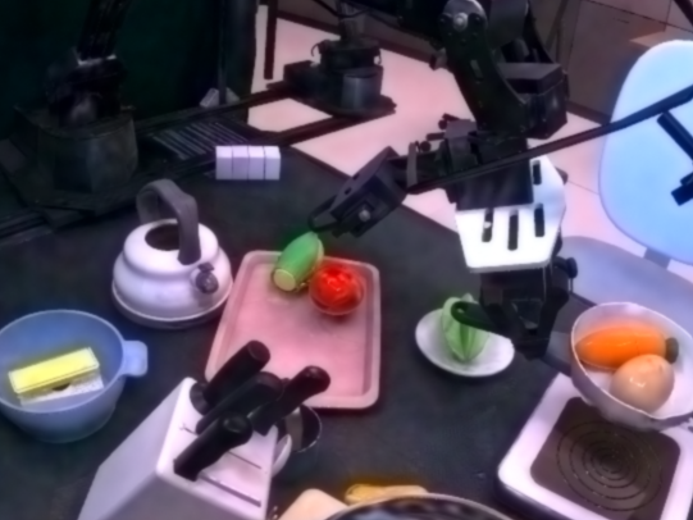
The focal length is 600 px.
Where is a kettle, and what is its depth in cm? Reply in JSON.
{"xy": [158, 272], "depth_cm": 54.0}
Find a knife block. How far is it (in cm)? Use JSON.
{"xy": [181, 518], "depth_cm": 28.2}
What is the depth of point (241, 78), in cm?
113.8
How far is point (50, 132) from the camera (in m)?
0.683
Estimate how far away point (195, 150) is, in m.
0.921
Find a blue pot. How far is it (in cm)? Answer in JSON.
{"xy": [127, 361], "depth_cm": 44.0}
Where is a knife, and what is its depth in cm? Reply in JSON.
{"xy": [214, 443], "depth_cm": 25.4}
